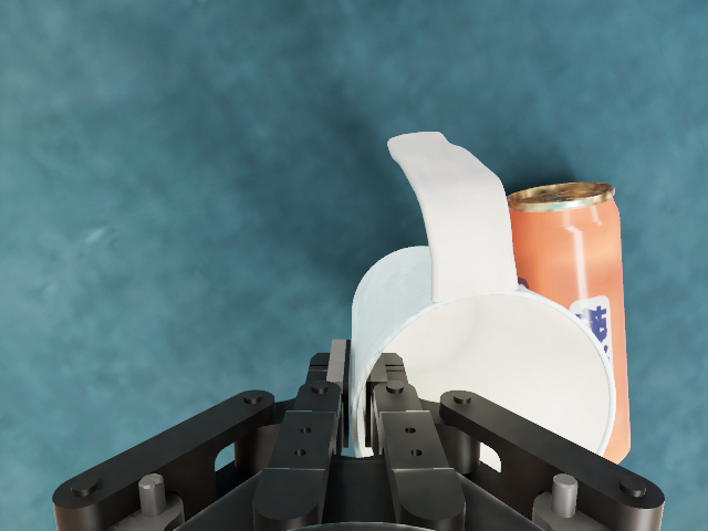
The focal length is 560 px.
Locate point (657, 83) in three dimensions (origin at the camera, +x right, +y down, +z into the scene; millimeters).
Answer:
(162, -97, 299)

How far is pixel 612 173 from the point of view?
1.014 ft

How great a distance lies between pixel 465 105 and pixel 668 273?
0.514 ft

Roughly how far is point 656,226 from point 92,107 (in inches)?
12.18

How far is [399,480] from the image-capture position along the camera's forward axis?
10.6 cm

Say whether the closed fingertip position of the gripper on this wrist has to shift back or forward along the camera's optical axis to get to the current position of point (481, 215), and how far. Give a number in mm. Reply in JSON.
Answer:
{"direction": "back", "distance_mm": 46}

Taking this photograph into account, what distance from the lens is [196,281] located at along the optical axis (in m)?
0.304

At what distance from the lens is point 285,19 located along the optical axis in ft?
0.905

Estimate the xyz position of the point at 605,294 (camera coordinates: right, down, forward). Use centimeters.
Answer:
(12.0, 1.4, 26.8)

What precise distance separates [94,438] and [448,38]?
293 millimetres

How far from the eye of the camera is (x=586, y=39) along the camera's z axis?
291 mm

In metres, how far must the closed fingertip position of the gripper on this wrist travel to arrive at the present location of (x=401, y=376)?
0.024

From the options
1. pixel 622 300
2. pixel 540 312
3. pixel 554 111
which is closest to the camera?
pixel 540 312

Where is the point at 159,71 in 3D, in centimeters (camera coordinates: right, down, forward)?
(-9.6, -9.6, 27.7)

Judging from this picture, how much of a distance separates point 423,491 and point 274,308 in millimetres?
216

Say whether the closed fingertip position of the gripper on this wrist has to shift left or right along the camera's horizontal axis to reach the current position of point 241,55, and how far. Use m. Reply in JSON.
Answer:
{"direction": "left", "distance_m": 0.057}

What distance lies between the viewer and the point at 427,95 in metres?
0.291

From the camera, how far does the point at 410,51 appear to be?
28.5 centimetres

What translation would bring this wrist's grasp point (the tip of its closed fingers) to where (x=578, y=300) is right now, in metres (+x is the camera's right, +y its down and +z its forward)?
(0.105, -0.021, 0.069)

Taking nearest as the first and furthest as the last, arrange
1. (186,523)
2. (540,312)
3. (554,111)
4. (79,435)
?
(186,523)
(540,312)
(554,111)
(79,435)

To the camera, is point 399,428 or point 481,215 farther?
point 481,215

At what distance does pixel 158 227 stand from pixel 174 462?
191 mm

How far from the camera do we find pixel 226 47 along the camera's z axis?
0.277 meters

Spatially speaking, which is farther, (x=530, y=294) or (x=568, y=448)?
(x=530, y=294)

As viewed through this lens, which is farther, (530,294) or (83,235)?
(83,235)

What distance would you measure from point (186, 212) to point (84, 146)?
59 mm

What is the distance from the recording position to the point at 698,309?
1.096ft
